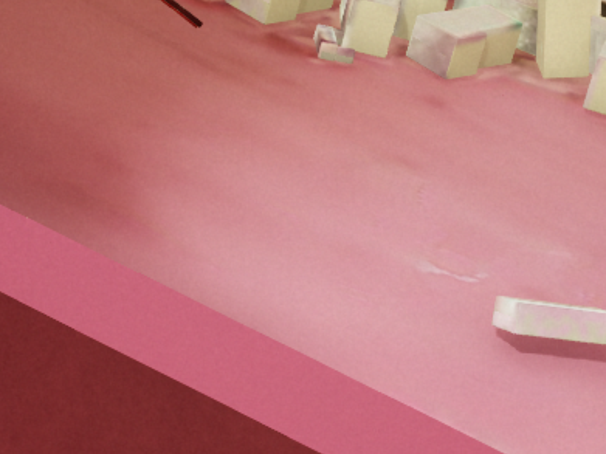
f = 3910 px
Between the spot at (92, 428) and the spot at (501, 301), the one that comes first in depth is the spot at (501, 301).
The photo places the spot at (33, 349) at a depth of one hundred twenty-nine centimetres.
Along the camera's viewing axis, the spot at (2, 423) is one hundred thirty-one centimetres out.
